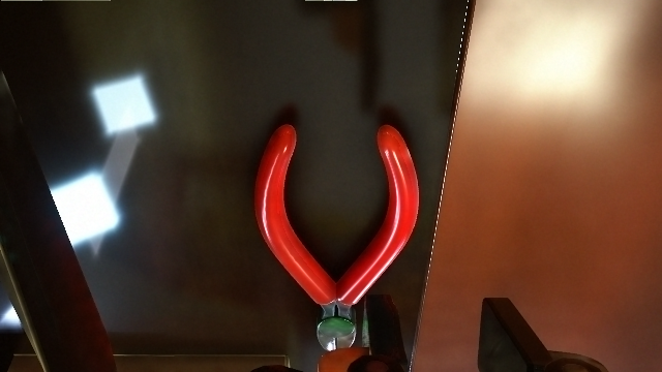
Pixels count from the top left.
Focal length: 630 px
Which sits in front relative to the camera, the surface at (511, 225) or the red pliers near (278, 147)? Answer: the red pliers near (278, 147)
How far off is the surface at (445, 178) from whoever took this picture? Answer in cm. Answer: 20 cm
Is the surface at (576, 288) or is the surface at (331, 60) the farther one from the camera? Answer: the surface at (576, 288)
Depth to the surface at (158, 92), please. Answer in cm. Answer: 18 cm
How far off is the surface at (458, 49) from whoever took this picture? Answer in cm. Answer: 17 cm
